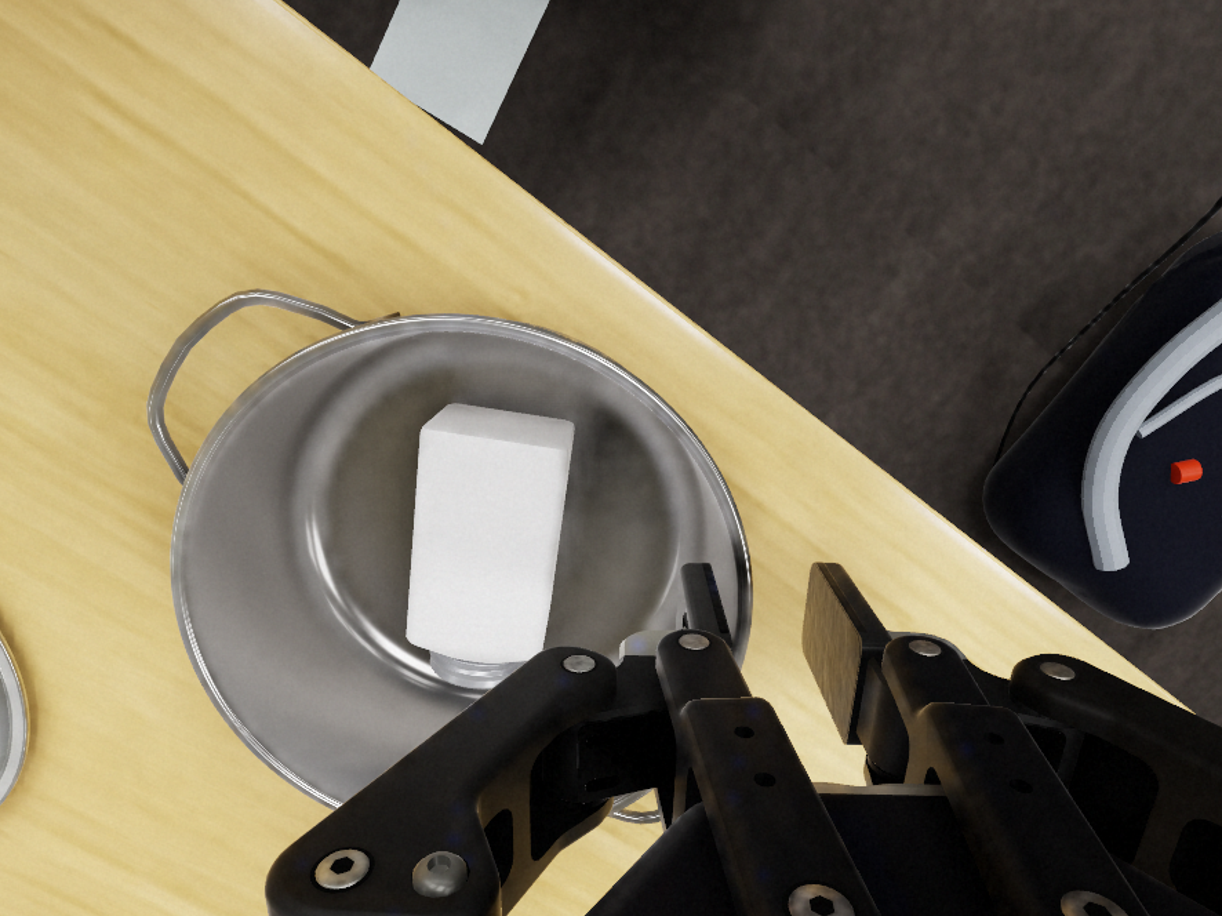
> Can you tell whether the white bottle at pixel (504, 469) is broader than 17 millimetres? (Y/N)
Y
> Need to know how long the white bottle at pixel (504, 469) is before moving on. Spell it out.
sixty-two millimetres
